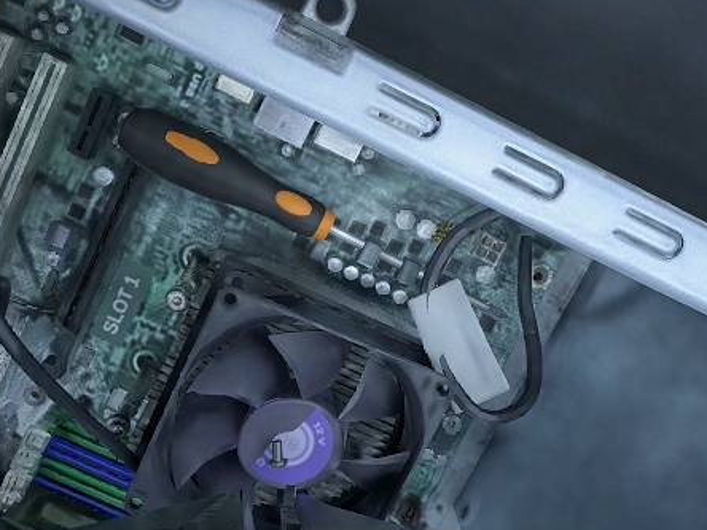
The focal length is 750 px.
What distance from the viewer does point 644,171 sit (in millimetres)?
305

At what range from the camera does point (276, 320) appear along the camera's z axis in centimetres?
22.4

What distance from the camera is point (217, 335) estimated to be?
0.725ft

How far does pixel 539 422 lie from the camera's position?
289 mm

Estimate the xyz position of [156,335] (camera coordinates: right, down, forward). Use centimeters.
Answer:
(-7.9, 2.7, 29.3)

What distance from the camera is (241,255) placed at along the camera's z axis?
26.7 centimetres

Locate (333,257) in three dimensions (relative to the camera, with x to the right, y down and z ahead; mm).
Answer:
(-8, -3, 283)

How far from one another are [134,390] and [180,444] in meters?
0.04

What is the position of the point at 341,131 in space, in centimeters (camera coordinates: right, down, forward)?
(-0.3, -2.5, 13.7)

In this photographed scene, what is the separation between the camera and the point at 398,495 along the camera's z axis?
0.786 feet

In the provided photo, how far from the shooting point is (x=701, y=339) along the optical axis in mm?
221

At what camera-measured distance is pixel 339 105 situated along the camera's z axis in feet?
0.45

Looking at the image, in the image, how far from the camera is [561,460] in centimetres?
26.2
